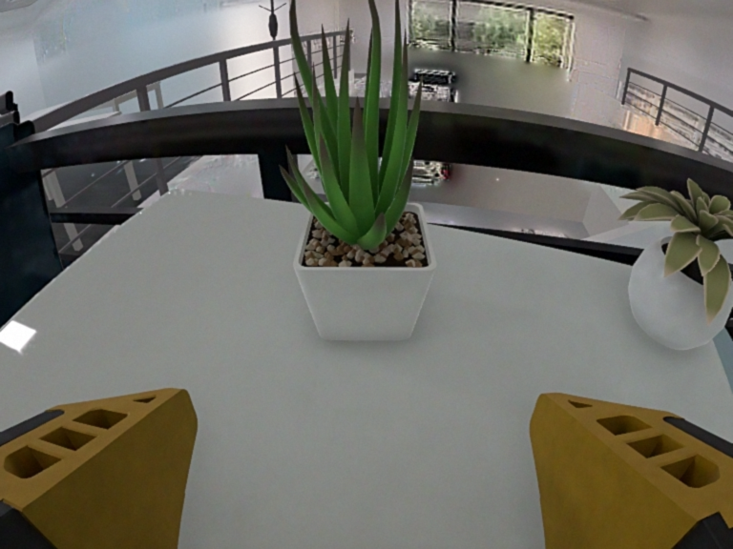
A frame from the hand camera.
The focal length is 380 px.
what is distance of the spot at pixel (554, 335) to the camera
about 6.4 inches

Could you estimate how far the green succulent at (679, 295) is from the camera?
about 5.1 inches

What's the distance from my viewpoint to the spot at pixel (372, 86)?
about 4.6 inches

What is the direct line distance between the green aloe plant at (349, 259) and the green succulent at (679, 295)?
about 5.8 inches

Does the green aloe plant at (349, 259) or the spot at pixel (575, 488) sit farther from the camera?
the green aloe plant at (349, 259)

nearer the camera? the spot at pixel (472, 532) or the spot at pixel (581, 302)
the spot at pixel (472, 532)

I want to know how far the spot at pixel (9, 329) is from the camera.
about 6.2 inches

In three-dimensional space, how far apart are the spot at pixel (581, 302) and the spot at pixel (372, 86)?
about 5.9 inches

